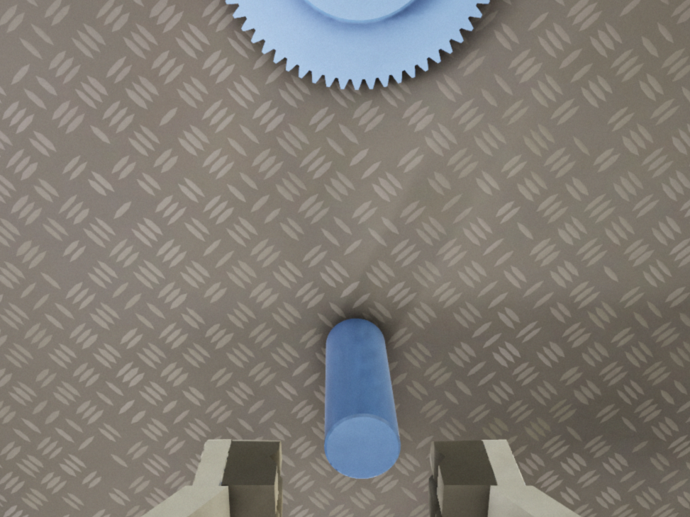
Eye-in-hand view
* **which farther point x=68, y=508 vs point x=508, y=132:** Point x=68, y=508.
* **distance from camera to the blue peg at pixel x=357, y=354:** 18 centimetres.
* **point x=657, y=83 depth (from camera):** 18 centimetres.
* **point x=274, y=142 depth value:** 18 centimetres.
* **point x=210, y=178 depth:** 19 centimetres.
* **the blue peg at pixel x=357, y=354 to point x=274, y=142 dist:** 6 centimetres.
